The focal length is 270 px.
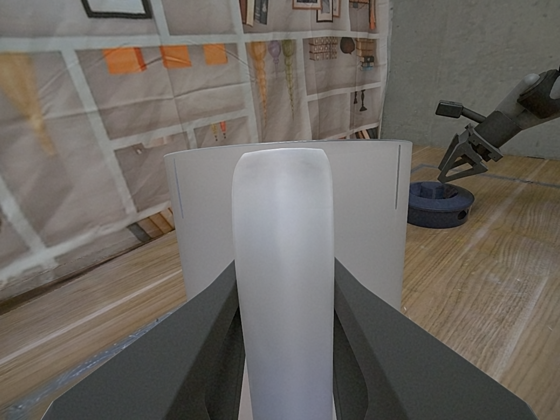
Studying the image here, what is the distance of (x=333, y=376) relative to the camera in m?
0.090

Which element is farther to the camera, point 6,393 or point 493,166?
point 493,166

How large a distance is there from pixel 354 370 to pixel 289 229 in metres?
0.050

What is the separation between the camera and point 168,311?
0.433 metres

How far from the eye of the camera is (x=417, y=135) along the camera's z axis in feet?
3.615

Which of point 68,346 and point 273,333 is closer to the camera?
point 273,333

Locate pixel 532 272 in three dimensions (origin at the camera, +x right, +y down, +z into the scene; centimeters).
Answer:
(39.0, 9.7, 42.4)

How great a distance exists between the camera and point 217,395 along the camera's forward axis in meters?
0.084

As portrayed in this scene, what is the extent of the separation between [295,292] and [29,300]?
0.631 m

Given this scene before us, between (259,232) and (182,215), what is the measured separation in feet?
0.255

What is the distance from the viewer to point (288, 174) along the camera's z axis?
0.089 m

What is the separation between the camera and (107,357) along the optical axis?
1.212 feet

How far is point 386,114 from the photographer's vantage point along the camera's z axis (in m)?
1.174

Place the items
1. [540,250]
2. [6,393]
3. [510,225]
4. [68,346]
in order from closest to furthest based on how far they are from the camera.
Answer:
[6,393] < [68,346] < [540,250] < [510,225]

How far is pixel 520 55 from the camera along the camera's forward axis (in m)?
0.797

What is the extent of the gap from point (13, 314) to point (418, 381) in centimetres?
65.3

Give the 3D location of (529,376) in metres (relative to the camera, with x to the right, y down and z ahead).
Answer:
(0.266, 0.178, 0.292)
